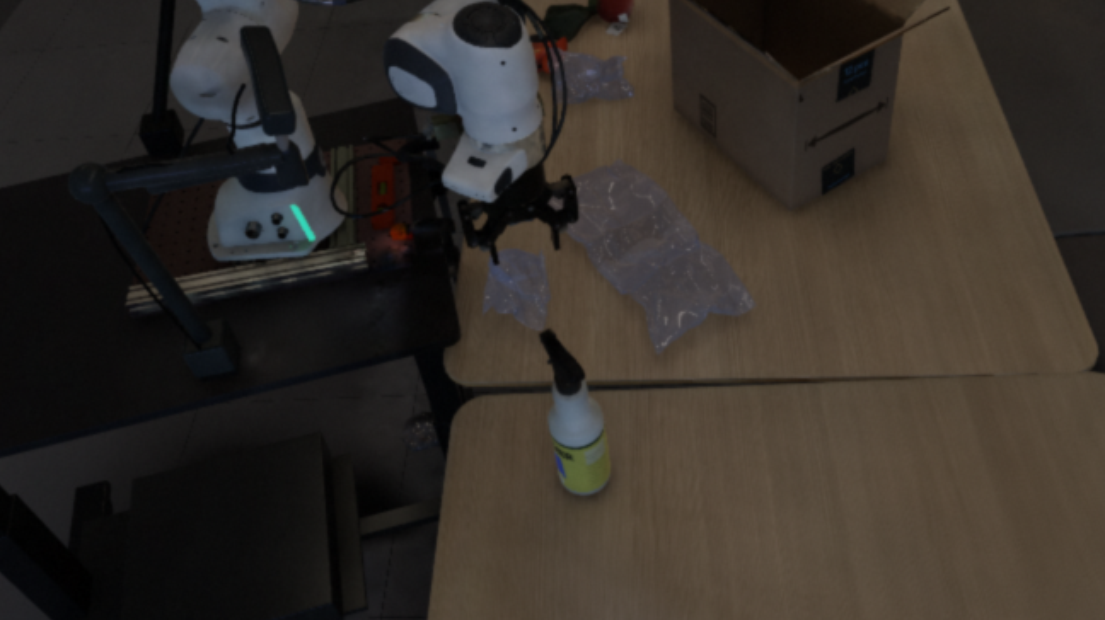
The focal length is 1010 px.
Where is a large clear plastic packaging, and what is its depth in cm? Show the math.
Position in the image: (657, 237)
Edge pixels: (610, 281), (689, 223)
Size in pixels = √((689 − 610)² + (281 − 223)²) = 98 px
Actual size ≈ 15.8 cm
Depth = focal length × actual size / size in pixels = 1010 × 15.8 / 98 = 162.8 cm
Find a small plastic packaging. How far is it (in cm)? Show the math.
Position in the image: (509, 287)
Edge pixels: (486, 282), (548, 290)
Size in pixels = √((548 − 486)² + (290 − 282)²) = 63 px
Actual size ≈ 9.5 cm
Depth = focal length × actual size / size in pixels = 1010 × 9.5 / 63 = 152.3 cm
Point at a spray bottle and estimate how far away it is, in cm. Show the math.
Position in the image: (584, 445)
Edge pixels: (552, 442), (605, 433)
Size in pixels = √((605 − 552)² + (442 − 433)²) = 54 px
Actual size ≈ 6.5 cm
Depth = focal length × actual size / size in pixels = 1010 × 6.5 / 54 = 121.6 cm
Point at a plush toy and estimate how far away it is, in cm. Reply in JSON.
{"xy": [558, 24], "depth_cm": 203.6}
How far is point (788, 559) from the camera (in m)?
1.209
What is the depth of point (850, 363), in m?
1.400
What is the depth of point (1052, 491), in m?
1.233
